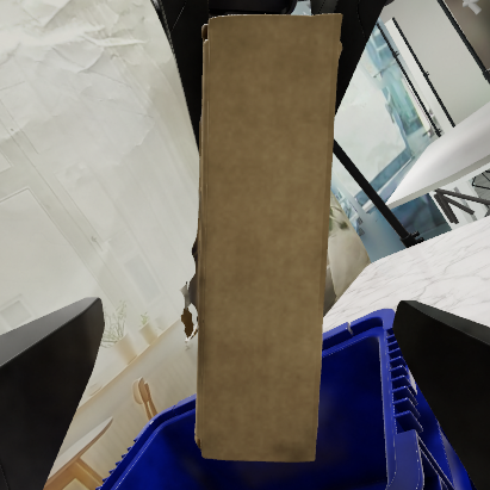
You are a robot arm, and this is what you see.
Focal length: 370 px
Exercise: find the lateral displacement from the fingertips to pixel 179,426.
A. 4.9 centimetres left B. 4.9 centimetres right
A. 4.9 centimetres left
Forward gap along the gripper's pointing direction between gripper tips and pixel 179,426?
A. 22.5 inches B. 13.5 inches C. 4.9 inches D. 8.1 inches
D. 8.1 inches
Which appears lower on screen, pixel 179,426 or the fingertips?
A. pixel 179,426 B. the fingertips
A. pixel 179,426
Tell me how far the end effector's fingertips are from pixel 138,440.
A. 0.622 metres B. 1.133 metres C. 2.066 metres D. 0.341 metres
D. 0.341 metres
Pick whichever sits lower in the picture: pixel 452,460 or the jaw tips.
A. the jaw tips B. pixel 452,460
B. pixel 452,460
